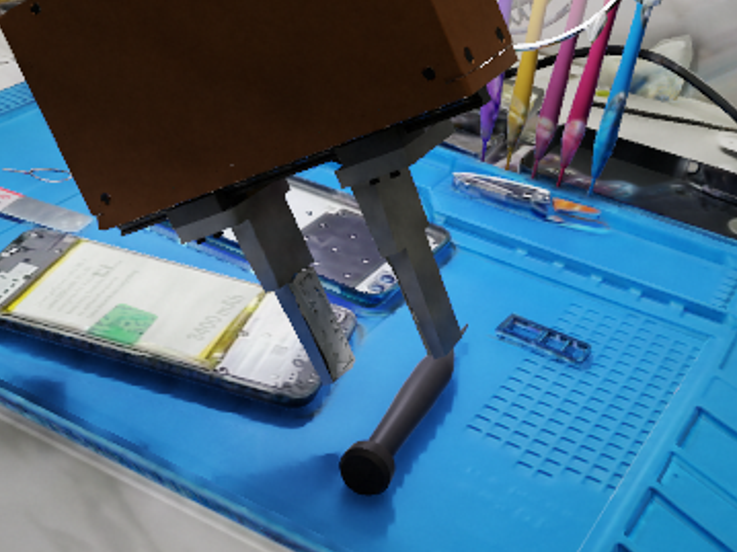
**Tell me: the opened phone at pixel <222, 321> or the spot at pixel <130, 62>, which is nearer the camera?**
the spot at pixel <130, 62>

**Need depth of the spot at pixel <709, 417> from the camera. (in centimeters)**
around 48.2 cm

**Which object lies further away from the lens, the spot at pixel <649, 335> or the spot at pixel <261, 11>?**
the spot at pixel <649, 335>

**How far back from the lens is the spot at pixel <200, 216>? (in centimeters)**
around 41.2 cm

**Tell me the distance from the viewpoint to the spot at pixel <272, 79>. (in centimeters)**
around 37.4 cm

**how far the spot at pixel <200, 216> from the opened phone at pixel <222, 321>
(in centimeters)**
around 8.2 cm

